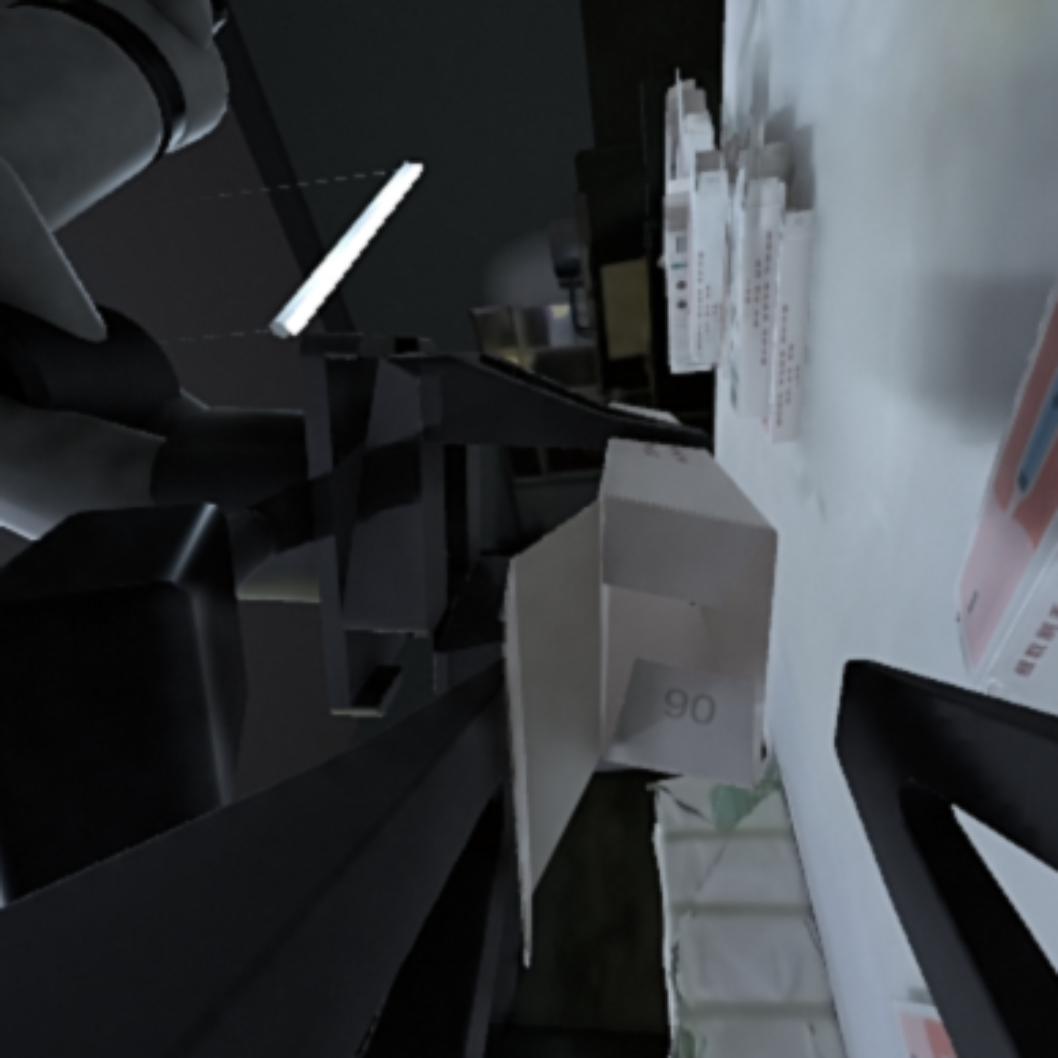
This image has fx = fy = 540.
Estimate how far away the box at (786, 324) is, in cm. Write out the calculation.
Physical span ≈ 19.2 cm
Endpoints: (778, 444), (794, 207)
Apparent span = √((794 − 778)² + (444 − 207)²) = 238 px
Depth = focal length × physical span / apparent span = 540 × 19.2 / 238 = 43.6 cm
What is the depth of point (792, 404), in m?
0.480
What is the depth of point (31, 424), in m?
0.131
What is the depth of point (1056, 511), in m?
0.132
